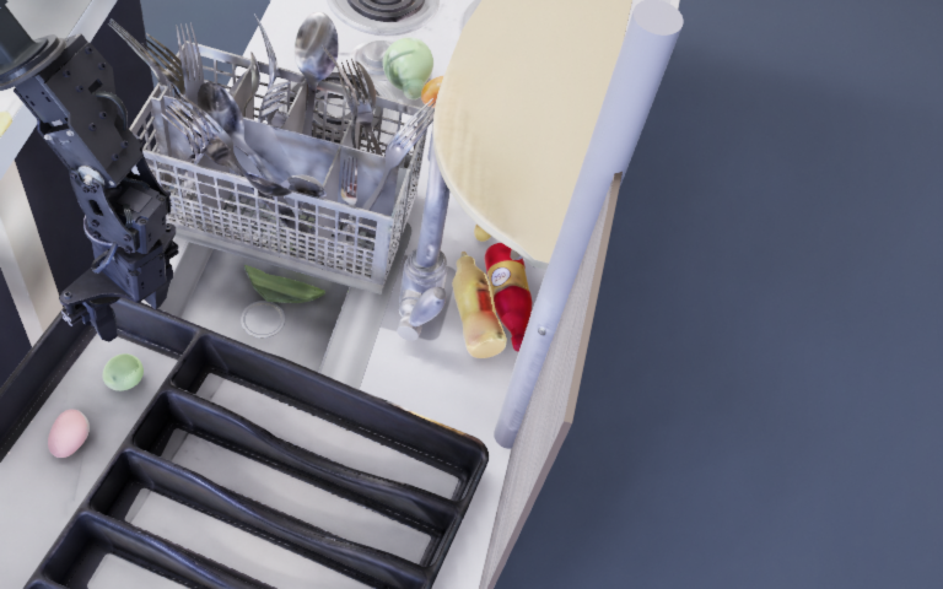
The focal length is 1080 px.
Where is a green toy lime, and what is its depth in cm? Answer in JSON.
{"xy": [129, 367], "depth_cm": 89.4}
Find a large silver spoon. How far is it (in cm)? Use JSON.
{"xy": [319, 31], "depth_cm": 96.3}
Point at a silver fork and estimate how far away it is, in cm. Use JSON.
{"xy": [208, 141], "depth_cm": 89.7}
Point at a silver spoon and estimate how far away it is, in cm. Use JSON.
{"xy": [219, 97], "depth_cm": 94.2}
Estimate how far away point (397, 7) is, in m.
1.210
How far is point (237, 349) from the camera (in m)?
0.912
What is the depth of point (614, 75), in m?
0.579
